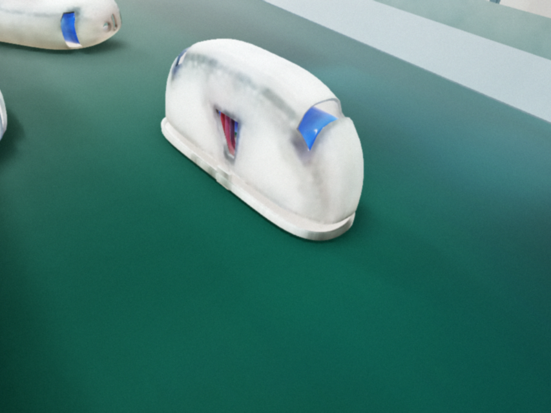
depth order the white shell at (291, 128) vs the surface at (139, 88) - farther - the surface at (139, 88)
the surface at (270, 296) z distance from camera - 11.6 cm
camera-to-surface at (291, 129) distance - 12.3 cm
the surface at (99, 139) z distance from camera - 17.0 cm
